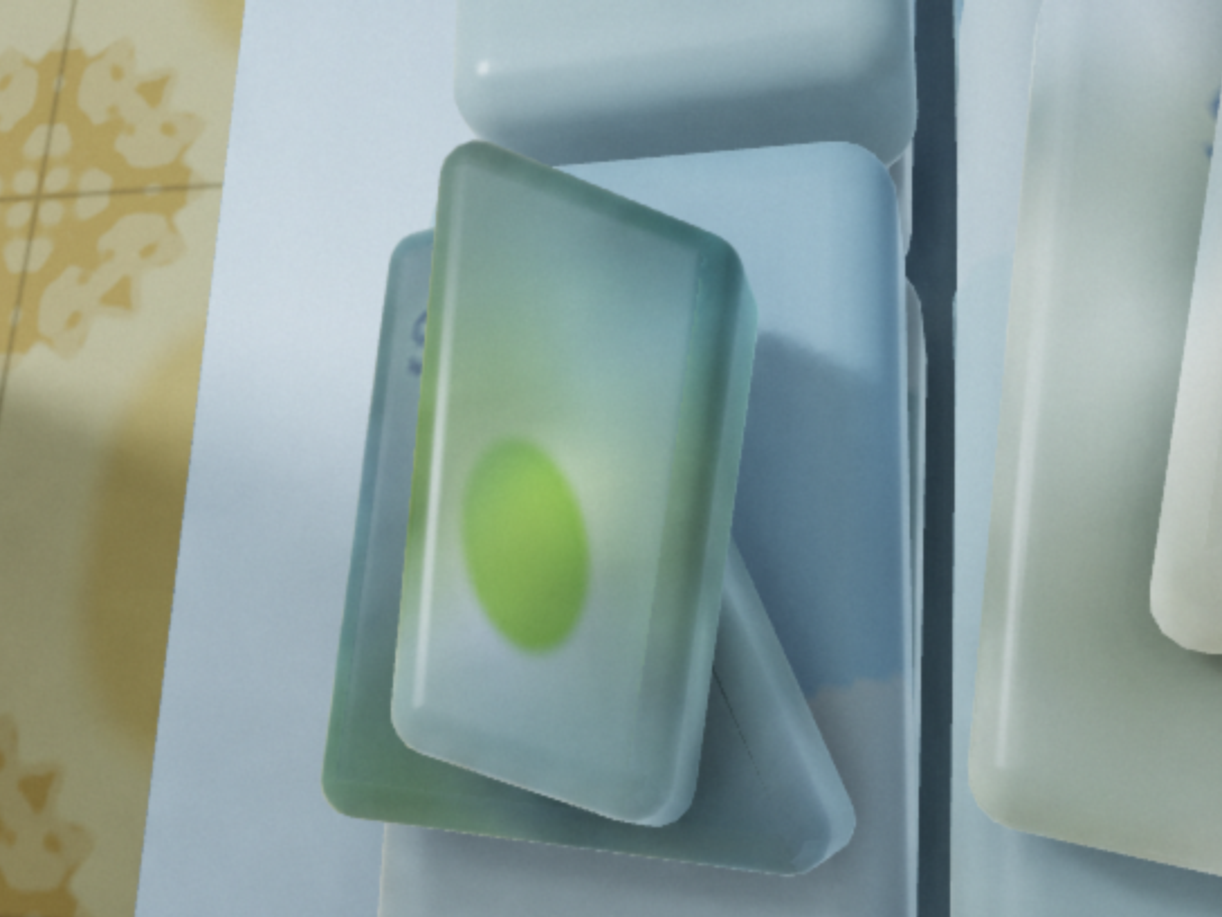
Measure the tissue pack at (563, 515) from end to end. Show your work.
Actual size ≈ 8.7 cm
Edges: (527, 788), (607, 188)
Size in pixels = sqrt((607 - 527)^2 + (788 - 188)^2) = 605 px
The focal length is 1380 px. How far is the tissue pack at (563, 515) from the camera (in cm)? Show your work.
Distance from the camera = focal length * actual size / size in pixels = 1380 * 8.7 / 605 = 19.8 cm
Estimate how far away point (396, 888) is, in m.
0.242
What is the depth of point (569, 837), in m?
0.210
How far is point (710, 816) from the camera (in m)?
0.204
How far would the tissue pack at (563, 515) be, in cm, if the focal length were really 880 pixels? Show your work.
Distance from the camera = focal length * actual size / size in pixels = 880 * 8.7 / 605 = 12.7 cm
